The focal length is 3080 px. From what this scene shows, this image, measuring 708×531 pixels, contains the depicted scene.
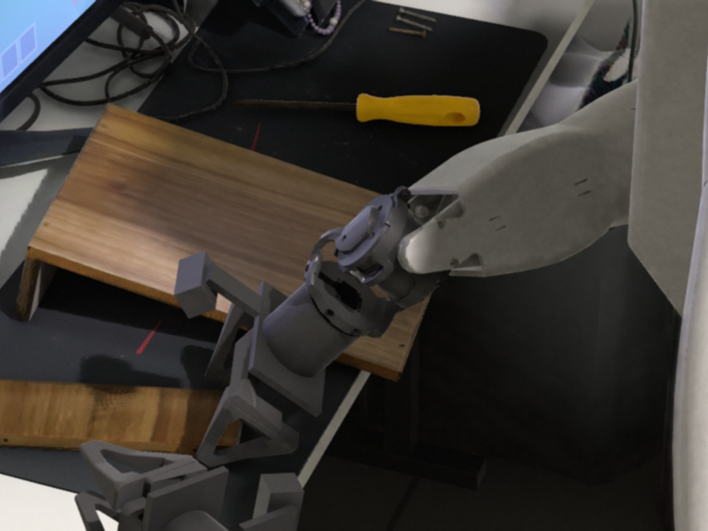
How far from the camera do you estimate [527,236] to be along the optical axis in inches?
87.70

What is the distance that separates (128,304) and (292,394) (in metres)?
0.27

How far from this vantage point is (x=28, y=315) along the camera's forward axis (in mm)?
2454

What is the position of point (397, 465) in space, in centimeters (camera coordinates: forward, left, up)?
(343.7, -4.9, -22.4)

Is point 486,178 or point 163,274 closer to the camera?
point 486,178

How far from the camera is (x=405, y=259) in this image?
2189 mm

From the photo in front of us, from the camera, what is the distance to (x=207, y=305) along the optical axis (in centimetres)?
224.7

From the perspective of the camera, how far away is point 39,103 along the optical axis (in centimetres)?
270.0

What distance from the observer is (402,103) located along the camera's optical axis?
2670 mm

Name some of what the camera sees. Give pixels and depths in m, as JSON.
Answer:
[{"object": "yellow screwdriver", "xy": [440, 110], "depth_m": 2.663}]

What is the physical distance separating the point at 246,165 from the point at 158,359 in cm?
21.2

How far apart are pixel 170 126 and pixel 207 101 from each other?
150mm

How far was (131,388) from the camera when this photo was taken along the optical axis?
2371mm

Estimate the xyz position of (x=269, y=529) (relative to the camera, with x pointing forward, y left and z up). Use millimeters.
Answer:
(2053, 56, -176)

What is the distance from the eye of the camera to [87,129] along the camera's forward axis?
104.24 inches

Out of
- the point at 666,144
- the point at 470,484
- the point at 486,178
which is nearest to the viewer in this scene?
the point at 666,144

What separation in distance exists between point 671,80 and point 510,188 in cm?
29.8

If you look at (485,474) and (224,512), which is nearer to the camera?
(224,512)
